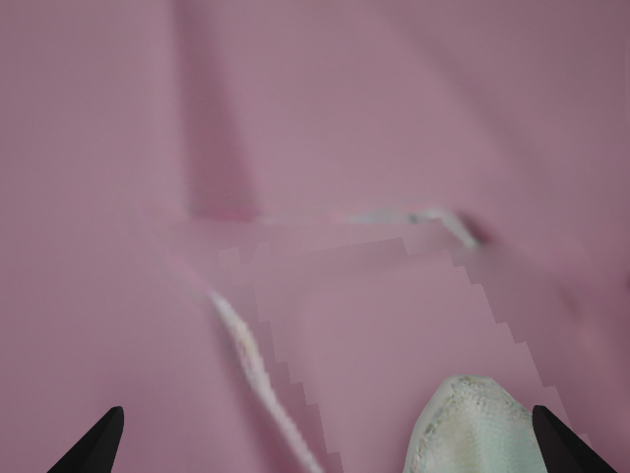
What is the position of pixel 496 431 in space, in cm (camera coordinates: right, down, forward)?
(6.8, 7.3, 21.9)

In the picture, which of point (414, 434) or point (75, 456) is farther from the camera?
point (414, 434)

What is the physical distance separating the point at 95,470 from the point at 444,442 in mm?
134

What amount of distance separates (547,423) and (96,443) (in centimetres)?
10.4

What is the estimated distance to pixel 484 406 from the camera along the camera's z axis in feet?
0.732

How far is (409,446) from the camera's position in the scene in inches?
9.32

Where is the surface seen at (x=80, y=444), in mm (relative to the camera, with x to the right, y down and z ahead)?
(-52, 46, 130)

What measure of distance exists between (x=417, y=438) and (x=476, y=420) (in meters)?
0.025

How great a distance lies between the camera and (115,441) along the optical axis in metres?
0.143

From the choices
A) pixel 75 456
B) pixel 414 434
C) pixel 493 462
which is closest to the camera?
pixel 75 456

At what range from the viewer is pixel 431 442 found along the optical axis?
22.3 centimetres

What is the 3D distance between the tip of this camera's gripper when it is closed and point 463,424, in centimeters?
8.4

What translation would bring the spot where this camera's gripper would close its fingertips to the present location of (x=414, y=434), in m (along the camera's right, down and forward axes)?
(0.036, 0.040, 0.074)

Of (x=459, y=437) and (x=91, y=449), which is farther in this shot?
(x=459, y=437)

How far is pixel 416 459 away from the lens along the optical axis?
228mm

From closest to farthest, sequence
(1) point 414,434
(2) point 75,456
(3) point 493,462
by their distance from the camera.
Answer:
(2) point 75,456 → (3) point 493,462 → (1) point 414,434

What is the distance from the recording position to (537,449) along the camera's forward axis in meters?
0.223

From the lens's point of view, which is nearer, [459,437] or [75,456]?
[75,456]

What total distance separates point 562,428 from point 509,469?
88 mm

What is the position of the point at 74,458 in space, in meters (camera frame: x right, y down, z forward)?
(-0.051, 0.047, 0.125)

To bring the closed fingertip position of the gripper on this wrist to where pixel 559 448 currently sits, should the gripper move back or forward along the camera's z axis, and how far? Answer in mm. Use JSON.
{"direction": "back", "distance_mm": 28}

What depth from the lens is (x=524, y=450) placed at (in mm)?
219

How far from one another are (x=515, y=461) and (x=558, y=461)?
0.295ft

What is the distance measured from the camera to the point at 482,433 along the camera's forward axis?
217mm

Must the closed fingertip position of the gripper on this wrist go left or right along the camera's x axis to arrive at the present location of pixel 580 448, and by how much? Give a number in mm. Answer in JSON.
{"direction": "right", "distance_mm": 55}

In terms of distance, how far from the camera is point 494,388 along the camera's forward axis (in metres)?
0.230
